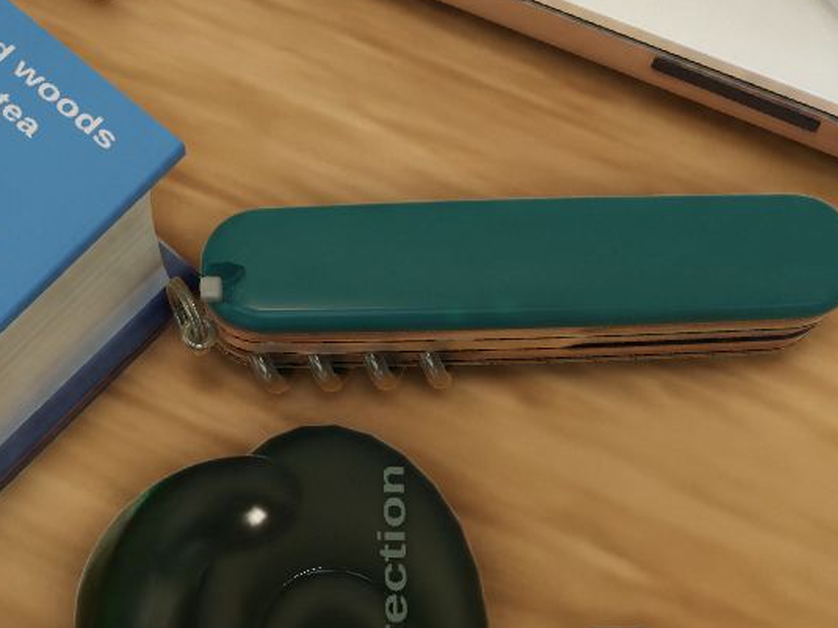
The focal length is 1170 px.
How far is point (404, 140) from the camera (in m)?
0.182
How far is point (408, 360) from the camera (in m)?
0.167
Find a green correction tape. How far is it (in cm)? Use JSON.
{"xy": [328, 599], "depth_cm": 14.1}
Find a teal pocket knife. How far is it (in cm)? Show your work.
Position in the image: (323, 310)
Opposite edges: (511, 199), (516, 363)
Size in pixels = √((516 - 511)² + (363 - 199)²) = 164 px
Physical size ≈ 2.3 cm
Distance from the camera = focal length · physical size / size in pixels = 1170 · 2.3 / 164 = 16.4 cm
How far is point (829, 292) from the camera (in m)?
0.153
